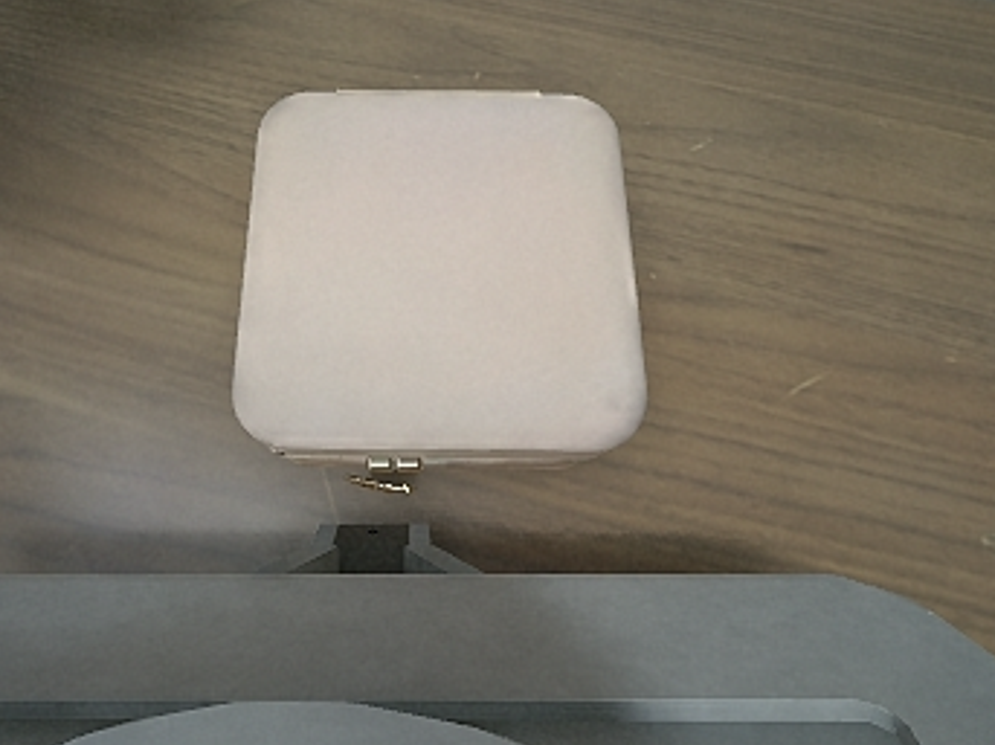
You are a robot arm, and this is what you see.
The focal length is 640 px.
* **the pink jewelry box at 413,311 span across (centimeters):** 9.8
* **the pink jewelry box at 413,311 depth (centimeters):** 15.5
